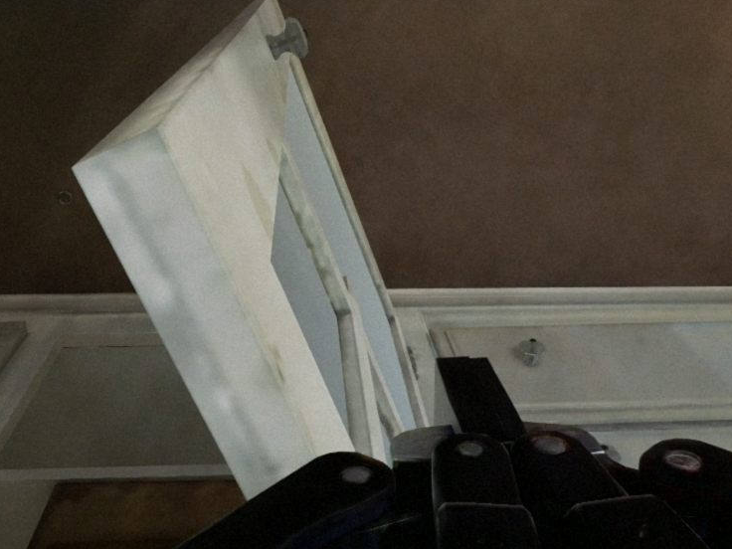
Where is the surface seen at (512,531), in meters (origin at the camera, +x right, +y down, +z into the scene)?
(0.017, 0.031, 0.096)

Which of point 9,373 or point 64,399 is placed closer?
point 9,373

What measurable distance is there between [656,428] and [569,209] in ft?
1.331

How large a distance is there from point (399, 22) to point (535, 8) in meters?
0.188

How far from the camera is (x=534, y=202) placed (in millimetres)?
1235

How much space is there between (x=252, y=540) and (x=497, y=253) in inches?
46.34

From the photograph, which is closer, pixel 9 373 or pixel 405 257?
pixel 9 373

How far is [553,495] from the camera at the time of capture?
11.1 cm

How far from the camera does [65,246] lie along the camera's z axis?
1.198 m

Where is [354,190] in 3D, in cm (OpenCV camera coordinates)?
(-1.7, -12.3, 120.6)

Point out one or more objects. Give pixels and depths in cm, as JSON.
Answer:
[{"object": "white glass cabinet door", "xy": [253, 166], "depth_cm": 30.4}]

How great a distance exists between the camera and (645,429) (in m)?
0.941

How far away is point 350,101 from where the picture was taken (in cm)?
116.3

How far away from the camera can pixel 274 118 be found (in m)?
0.447

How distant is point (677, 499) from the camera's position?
0.381 ft

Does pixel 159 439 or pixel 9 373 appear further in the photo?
pixel 159 439

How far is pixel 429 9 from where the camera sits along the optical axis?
1.131m

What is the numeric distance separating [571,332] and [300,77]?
51.0 cm
